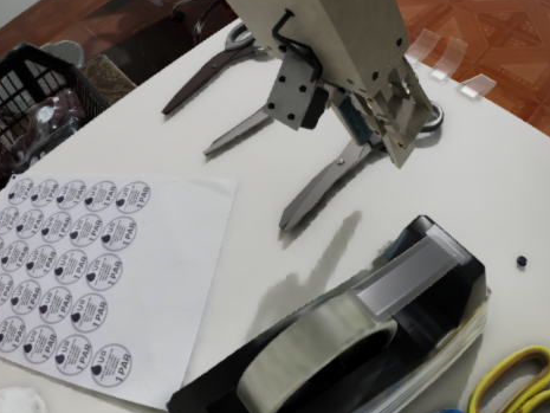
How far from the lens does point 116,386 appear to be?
32.1cm

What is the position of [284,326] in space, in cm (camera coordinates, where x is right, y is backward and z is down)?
(0.6, -24.4, 6.4)

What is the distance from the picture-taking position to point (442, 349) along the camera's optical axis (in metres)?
0.245

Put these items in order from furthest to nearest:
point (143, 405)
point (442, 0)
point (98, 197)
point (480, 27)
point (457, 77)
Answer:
point (442, 0), point (480, 27), point (457, 77), point (98, 197), point (143, 405)

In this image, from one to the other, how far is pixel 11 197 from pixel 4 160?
0.440 metres

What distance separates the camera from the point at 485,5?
69.52 inches

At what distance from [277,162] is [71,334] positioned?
23.6 centimetres

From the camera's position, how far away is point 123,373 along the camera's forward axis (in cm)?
32.7

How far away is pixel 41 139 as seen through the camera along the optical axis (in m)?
0.787

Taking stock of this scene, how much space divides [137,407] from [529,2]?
84.74 inches

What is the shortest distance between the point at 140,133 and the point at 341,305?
1.126ft

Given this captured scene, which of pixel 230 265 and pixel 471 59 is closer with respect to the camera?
pixel 230 265

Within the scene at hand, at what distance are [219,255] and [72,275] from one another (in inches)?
5.53

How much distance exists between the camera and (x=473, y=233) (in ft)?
1.099

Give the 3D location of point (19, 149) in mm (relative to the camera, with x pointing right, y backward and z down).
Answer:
(-527, -845, -111)

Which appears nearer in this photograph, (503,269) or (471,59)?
(503,269)

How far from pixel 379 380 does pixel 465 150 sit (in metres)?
0.232

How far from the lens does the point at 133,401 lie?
30.9cm

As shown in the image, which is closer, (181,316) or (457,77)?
(181,316)

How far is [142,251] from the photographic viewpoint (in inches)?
15.30

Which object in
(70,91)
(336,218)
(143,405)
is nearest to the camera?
(143,405)

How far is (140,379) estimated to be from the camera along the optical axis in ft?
1.055

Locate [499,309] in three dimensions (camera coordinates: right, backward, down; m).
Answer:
(0.161, -0.299, 0.075)
